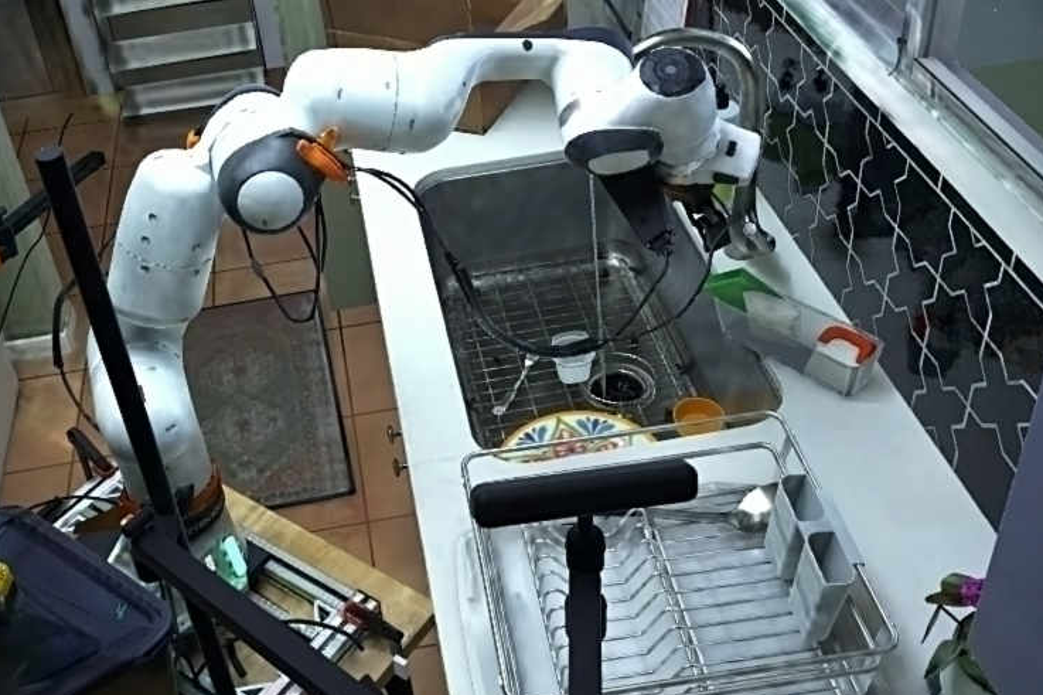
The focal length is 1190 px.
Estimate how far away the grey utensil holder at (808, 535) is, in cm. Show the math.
True size ≈ 15.5 cm
Opposite edges: (782, 477), (838, 612)
Size in the image = √((838 − 782)² + (612 − 477)²) = 146 px
Distance from the camera = focal length × true size / size in the image = 1190 × 15.5 / 146 = 126.3 cm
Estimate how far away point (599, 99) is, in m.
1.331
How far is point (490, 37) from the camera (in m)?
1.353
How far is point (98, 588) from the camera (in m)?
1.411
